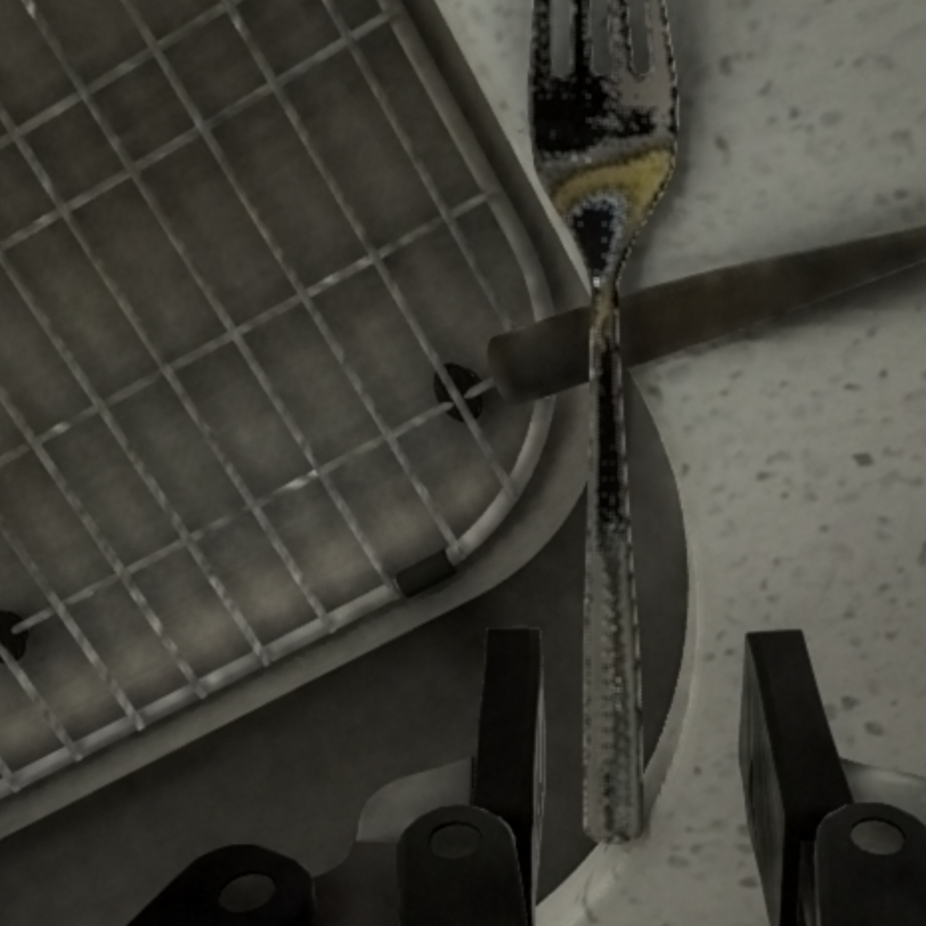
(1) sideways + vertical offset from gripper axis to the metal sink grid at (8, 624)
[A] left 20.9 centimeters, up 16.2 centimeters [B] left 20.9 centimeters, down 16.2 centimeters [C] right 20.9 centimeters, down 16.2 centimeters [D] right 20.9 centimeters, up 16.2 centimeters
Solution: [B]
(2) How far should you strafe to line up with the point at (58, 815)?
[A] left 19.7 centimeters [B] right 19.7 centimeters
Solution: [A]
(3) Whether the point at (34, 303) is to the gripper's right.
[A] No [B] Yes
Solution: [A]
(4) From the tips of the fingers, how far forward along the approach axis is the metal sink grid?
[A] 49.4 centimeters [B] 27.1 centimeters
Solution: [B]
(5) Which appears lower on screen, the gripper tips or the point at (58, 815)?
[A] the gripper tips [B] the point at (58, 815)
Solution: [B]
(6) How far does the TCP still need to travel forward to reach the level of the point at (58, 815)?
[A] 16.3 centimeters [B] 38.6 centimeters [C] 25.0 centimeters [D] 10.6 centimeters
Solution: [C]
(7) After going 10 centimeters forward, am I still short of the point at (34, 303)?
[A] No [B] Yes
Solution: [B]
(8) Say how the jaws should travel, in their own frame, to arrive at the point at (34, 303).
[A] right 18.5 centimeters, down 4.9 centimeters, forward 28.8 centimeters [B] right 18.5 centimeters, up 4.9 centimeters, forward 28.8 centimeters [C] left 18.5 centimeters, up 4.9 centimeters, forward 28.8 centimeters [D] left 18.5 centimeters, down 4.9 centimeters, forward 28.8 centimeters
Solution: [D]
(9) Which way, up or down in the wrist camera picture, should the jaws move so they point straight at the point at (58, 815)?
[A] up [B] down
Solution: [B]
